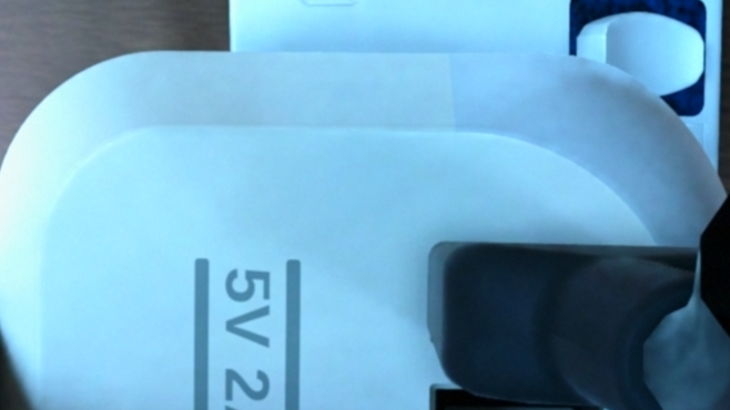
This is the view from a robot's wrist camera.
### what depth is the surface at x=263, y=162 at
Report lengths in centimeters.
7cm.

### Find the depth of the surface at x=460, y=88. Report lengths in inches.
3in.

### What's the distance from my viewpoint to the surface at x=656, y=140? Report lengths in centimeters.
7cm.

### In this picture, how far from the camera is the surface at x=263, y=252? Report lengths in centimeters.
7cm.

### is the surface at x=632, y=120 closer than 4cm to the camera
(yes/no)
No.

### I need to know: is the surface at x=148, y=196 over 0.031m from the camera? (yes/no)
Yes.

